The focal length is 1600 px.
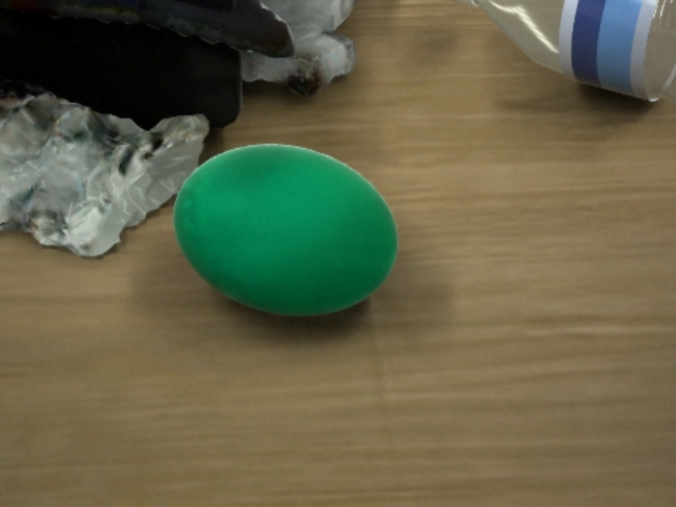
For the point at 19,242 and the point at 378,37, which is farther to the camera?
the point at 378,37

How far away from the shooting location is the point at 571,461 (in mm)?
457

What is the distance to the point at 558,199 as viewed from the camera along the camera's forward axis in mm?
560

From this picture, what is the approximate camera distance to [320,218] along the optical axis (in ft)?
1.588

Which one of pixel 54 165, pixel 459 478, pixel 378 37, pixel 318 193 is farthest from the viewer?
pixel 378 37

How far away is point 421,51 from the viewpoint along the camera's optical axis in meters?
0.643

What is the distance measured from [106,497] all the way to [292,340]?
84 millimetres

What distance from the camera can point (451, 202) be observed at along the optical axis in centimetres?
55.9

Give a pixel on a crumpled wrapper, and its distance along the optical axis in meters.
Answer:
[82, 185], 0.544 meters

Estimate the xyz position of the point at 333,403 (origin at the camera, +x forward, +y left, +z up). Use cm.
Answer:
(47.7, 0.1, -4.5)

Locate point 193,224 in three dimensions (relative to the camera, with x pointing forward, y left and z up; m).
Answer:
(0.497, 0.045, 0.009)

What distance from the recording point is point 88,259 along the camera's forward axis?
1.754 ft

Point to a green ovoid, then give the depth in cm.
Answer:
(264,233), 48.4 cm

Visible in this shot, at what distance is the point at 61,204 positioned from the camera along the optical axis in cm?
54.4

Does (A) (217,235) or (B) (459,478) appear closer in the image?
(B) (459,478)

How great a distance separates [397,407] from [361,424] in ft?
0.043

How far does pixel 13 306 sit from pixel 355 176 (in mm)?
118

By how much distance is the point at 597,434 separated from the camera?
46.6 centimetres

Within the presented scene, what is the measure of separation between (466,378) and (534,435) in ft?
0.102
